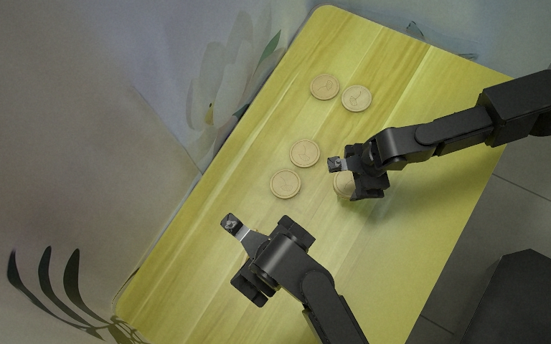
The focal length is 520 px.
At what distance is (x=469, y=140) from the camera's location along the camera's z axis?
1014 millimetres

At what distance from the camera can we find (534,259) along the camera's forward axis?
1.600 meters

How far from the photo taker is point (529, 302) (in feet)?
5.113

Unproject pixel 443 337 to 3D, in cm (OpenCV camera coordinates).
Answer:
(57.0, 56.5, 177.8)

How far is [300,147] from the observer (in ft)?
4.222

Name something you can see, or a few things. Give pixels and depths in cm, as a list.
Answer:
- pale wooden coaster (354, 103): 131.2 cm
- tan wooden coaster (304, 158): 127.5 cm

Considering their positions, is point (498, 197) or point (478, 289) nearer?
point (478, 289)

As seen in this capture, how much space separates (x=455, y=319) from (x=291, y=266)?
127.5 centimetres

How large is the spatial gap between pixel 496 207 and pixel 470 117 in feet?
3.422

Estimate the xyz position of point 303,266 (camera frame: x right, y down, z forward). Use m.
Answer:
(0.039, 0.133, 0.732)

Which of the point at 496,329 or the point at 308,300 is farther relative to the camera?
the point at 496,329

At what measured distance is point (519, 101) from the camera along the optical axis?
0.978 metres

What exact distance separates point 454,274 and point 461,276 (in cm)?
2.5

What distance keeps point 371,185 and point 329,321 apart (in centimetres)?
41.9

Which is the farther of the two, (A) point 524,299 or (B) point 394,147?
(A) point 524,299

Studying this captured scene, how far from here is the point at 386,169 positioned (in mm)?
1026

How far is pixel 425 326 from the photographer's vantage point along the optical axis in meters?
1.798

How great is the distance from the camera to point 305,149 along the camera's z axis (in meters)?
1.284
